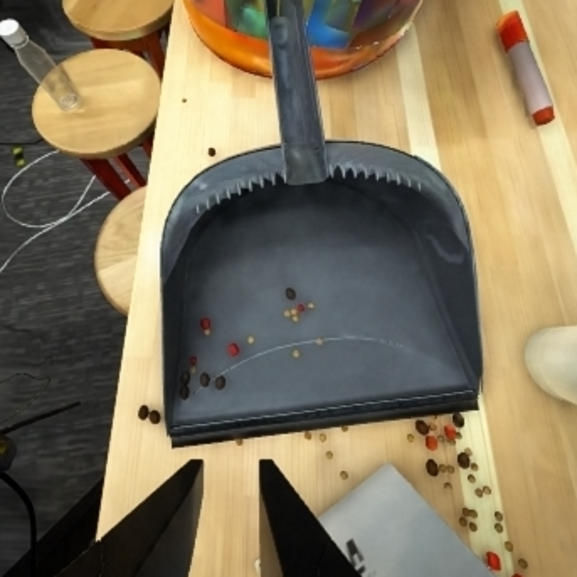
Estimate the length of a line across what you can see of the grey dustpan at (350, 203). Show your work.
Physical size ≈ 19.4 cm
Opposite edges: (165, 219), (457, 195)
Size in the image = √((457 − 165)² + (219 − 195)²) = 293 px
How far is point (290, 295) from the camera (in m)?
0.212
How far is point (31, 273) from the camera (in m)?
1.214
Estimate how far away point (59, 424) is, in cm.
106.1
